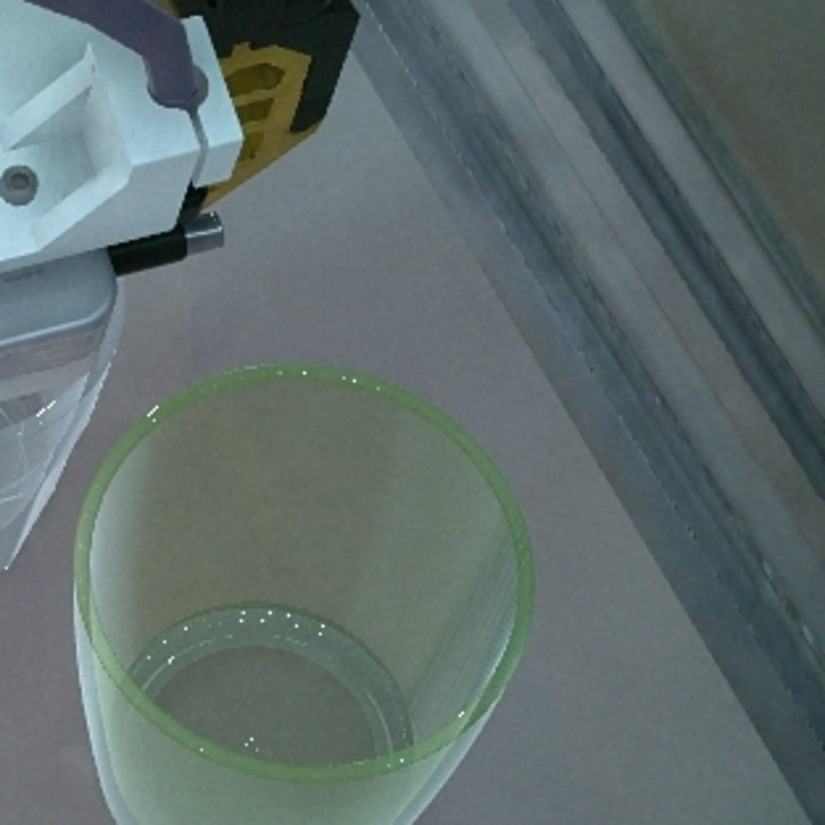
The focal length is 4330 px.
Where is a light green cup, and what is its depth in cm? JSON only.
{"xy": [301, 741], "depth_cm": 76.2}
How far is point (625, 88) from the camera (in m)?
0.87
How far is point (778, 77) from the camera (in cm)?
83.9
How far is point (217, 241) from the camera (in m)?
0.62
